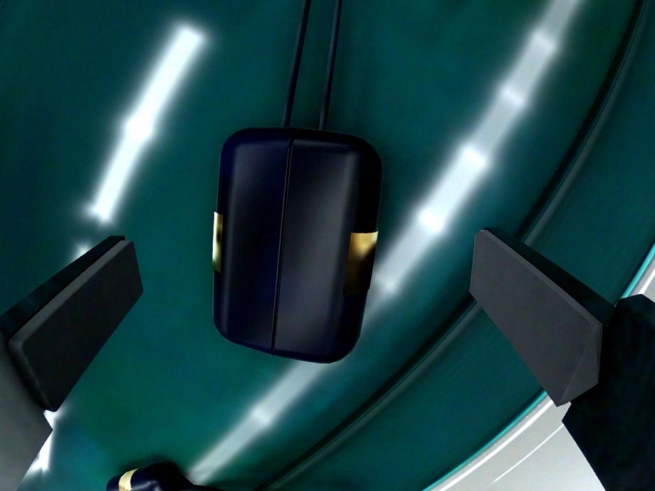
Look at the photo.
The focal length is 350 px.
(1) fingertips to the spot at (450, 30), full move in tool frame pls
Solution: Right: 0.060 metres, up: 0.070 metres, forward: 0.067 metres.
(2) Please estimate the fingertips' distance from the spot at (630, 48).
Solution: 0.165 metres.
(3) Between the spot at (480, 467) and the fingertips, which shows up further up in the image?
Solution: The fingertips.
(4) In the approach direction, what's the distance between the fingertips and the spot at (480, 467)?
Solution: 0.014 metres.
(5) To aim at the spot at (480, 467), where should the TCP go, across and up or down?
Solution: Right: 0.091 metres, down: 0.123 metres.
